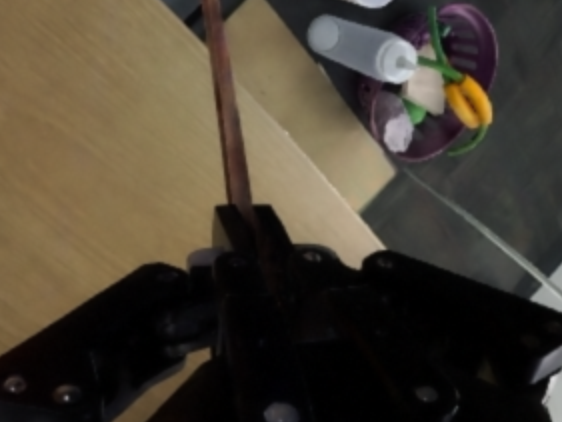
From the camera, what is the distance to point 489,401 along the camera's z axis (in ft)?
0.288

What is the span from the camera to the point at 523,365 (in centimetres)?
9.7

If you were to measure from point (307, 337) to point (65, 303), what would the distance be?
351mm

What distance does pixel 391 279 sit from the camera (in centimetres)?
12.6

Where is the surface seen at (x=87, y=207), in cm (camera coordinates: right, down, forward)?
(-14.9, -0.1, 37.3)

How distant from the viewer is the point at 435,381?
0.084 metres

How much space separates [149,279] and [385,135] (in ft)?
1.755

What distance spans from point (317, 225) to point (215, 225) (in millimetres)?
306

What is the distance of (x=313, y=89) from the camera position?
2.111 feet

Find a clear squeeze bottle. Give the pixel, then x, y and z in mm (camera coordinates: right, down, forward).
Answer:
[331, 31], at (63, -202, 558)

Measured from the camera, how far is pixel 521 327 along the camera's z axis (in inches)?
4.17

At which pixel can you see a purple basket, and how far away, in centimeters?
(443, 135), 67.0 centimeters

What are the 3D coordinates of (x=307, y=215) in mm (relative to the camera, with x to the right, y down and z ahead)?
(23, 4, 456)

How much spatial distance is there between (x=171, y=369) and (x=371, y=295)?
0.051 metres

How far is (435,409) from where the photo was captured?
77 mm

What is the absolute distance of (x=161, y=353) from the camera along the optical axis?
120 mm
